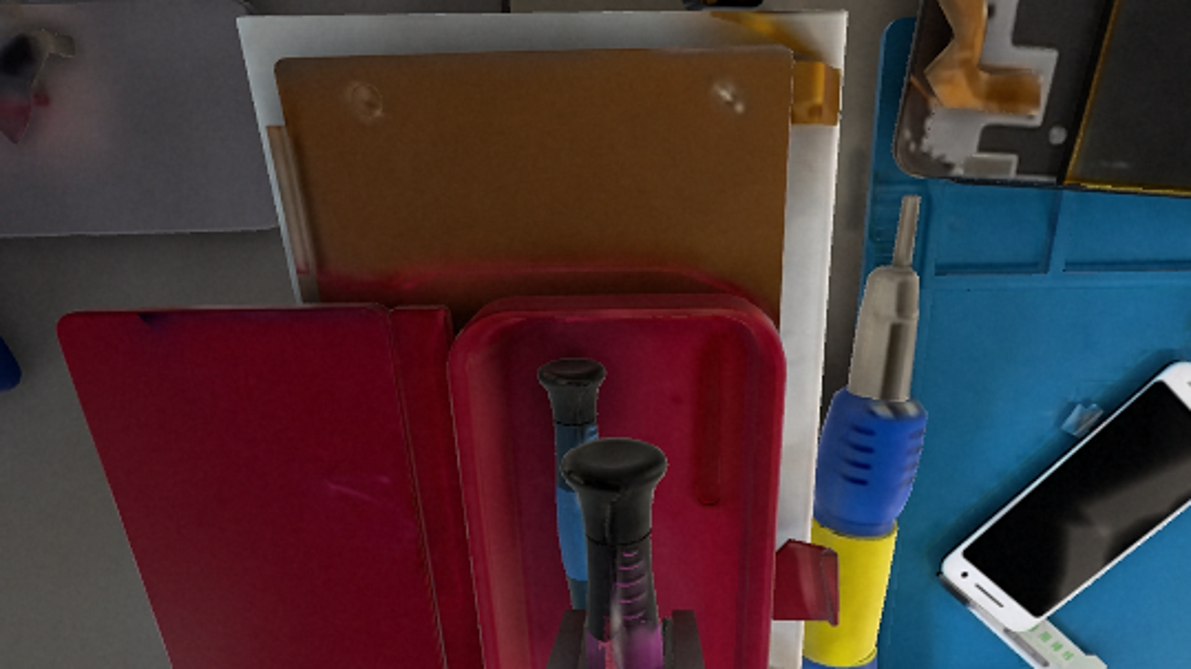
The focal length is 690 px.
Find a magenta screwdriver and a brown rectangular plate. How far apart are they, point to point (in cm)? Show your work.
Magenta screwdriver: pixel (613, 579), depth ≈ 11.1 cm
Brown rectangular plate: pixel (500, 144), depth ≈ 16.1 cm
Gap in the image plane ≈ 9.6 cm
Depth gap = 16.1 - 11.1 = 5.0 cm
Straight-line distance = sqrt(gap in the image plane^2 + depth gap^2) = sqrt(9.6^2 + 5.0^2) = 10.8 cm
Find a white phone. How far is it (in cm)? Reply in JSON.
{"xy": [1130, 497], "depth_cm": 28.3}
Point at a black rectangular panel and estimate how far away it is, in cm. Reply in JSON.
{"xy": [1181, 62], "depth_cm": 20.5}
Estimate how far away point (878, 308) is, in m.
0.231
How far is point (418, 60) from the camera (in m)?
0.155
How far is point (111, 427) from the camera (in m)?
0.178
